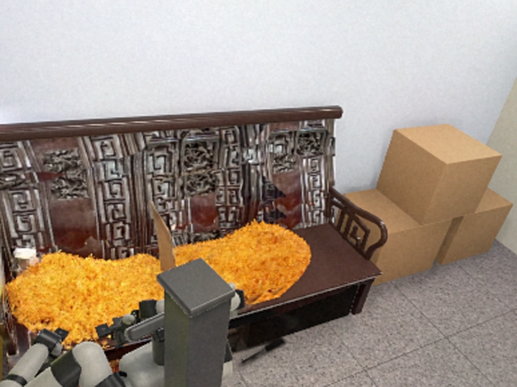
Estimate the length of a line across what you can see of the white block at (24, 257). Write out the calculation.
Actual size ≈ 12.4 cm
Edge pixels: (10, 266), (35, 251)
Size in the image = sqrt((35 - 10)^2 + (266 - 251)^2) = 29 px
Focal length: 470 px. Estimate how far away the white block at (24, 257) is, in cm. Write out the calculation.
Depth = focal length * actual size / size in the image = 470 * 12.4 / 29 = 201.0 cm
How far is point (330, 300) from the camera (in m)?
2.504
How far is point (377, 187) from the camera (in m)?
3.071
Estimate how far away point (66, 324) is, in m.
1.851
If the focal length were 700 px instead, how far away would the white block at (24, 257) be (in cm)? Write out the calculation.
Depth = focal length * actual size / size in the image = 700 * 12.4 / 29 = 299.3 cm
